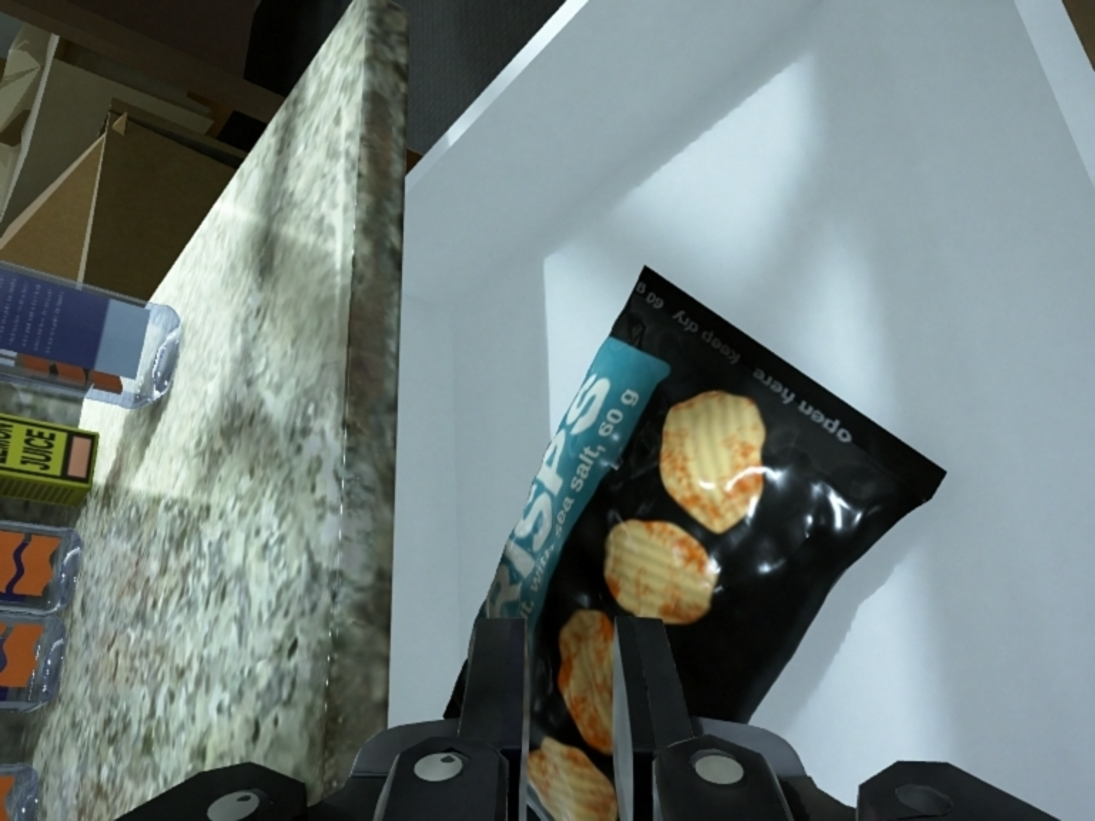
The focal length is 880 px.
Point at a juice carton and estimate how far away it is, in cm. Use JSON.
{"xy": [46, 458], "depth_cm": 64.7}
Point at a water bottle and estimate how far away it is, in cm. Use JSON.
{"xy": [59, 344], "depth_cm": 49.9}
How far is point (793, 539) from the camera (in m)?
0.28
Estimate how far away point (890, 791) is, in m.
0.08
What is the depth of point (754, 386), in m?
0.33
